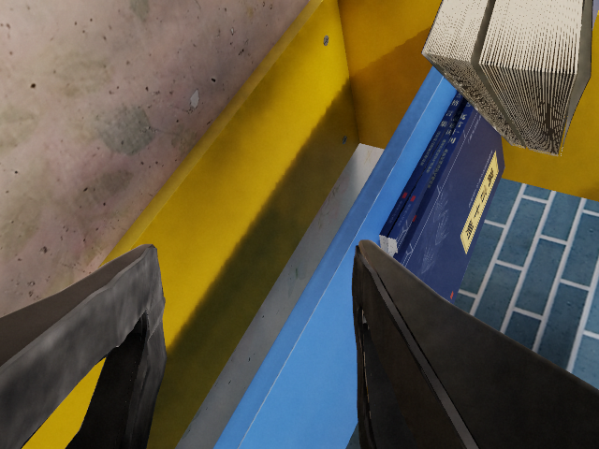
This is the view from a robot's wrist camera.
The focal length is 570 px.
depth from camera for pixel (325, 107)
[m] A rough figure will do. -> 0.56
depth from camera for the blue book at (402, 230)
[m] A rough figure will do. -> 0.38
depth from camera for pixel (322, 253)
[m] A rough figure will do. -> 0.69
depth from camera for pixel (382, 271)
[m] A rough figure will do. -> 0.09
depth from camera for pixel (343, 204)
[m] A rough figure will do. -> 0.70
